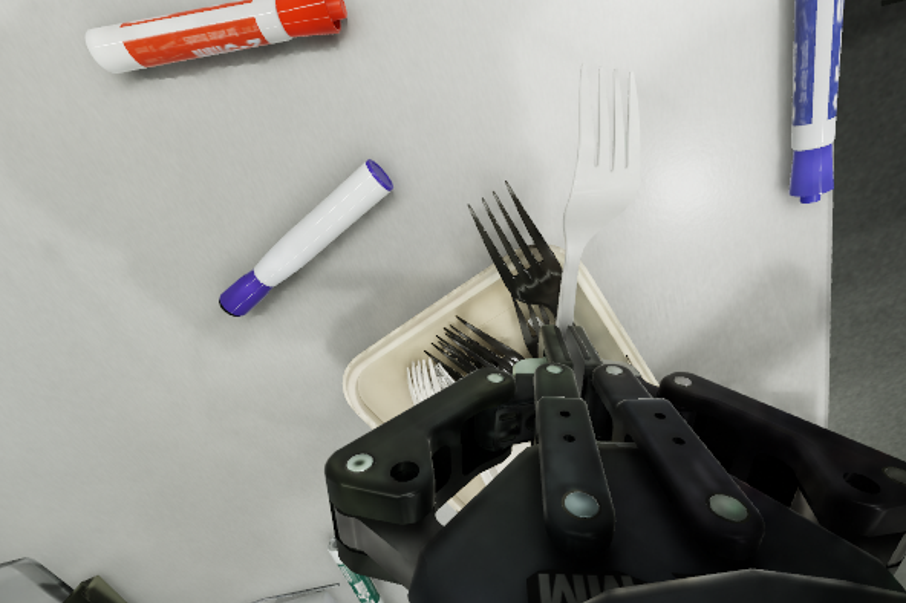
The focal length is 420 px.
**How big is the sideways gap from the hand to the red marker located at (140, 52), and which way, in cm?**
Left by 19.3 centimeters.

**Estimate the gripper-frame move that brings the fingertips to the black fork located at (536, 282). Answer in cm.**
Left by 0.6 centimeters, up by 1.6 centimeters, forward by 4.0 centimeters.

**Tell me the distance from the camera to the red marker located at (140, 52). Answer in cm.**
19.7 centimeters.

**Which way in the onboard image, up or down, gets the tool pointing at the red marker located at (140, 52)?**
Up.

